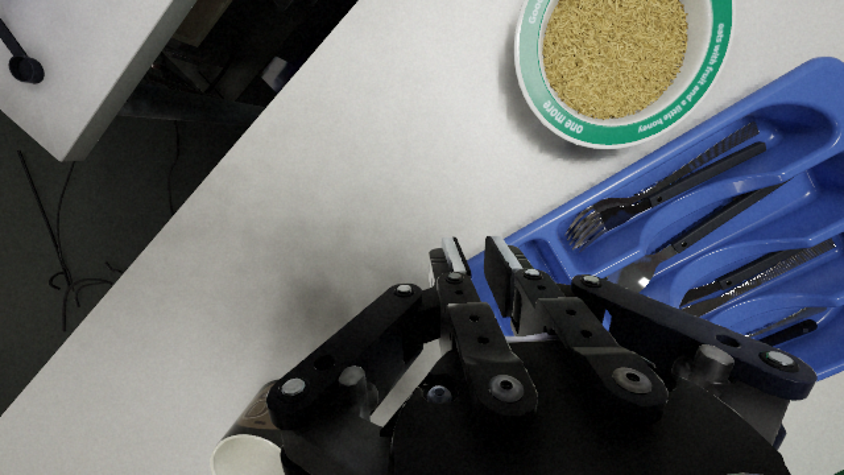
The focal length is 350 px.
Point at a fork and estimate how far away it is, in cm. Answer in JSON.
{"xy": [620, 214], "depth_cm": 34.9}
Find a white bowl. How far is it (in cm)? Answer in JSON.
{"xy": [719, 32], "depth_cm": 27.2}
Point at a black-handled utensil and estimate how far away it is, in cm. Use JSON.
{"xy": [801, 330], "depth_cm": 36.6}
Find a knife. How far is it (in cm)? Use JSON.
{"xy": [745, 286], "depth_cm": 36.2}
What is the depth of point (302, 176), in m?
0.371
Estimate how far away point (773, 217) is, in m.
0.344
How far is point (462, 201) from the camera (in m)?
0.366
